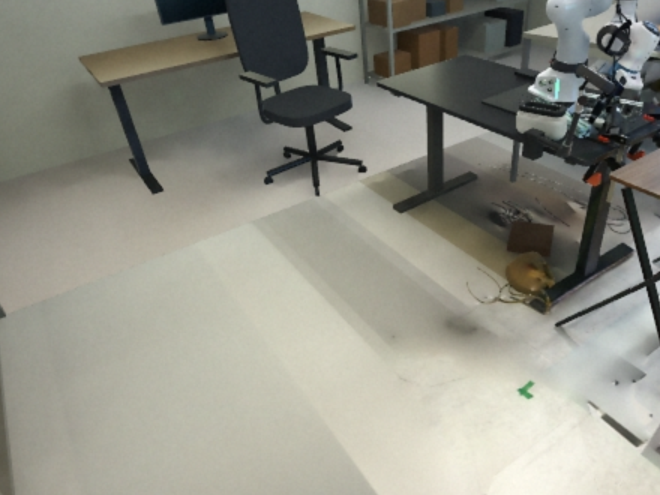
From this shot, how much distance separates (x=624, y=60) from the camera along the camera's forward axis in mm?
1618

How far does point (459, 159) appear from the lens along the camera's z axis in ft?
10.747

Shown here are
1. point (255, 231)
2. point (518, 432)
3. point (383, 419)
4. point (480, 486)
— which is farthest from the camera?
point (255, 231)

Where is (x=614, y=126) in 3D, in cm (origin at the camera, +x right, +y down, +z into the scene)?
(97.1, -41.3, 169.7)

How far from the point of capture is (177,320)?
233.0cm

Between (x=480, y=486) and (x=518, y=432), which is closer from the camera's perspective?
(x=480, y=486)

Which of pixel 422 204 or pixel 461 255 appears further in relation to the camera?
pixel 422 204

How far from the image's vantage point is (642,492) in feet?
4.774

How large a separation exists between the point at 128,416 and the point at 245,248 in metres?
1.033

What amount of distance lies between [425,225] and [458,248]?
260 mm

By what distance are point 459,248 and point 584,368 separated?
85.8cm

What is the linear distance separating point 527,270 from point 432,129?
925 millimetres

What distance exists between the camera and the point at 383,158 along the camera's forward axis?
3.406 meters

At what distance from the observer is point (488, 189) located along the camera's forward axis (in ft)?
9.633

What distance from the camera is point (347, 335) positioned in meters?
2.127

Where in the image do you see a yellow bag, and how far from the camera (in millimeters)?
[531,270], 2189 millimeters

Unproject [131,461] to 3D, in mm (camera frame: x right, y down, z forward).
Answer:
(-650, 704, 1782)

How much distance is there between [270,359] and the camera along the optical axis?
2073 mm
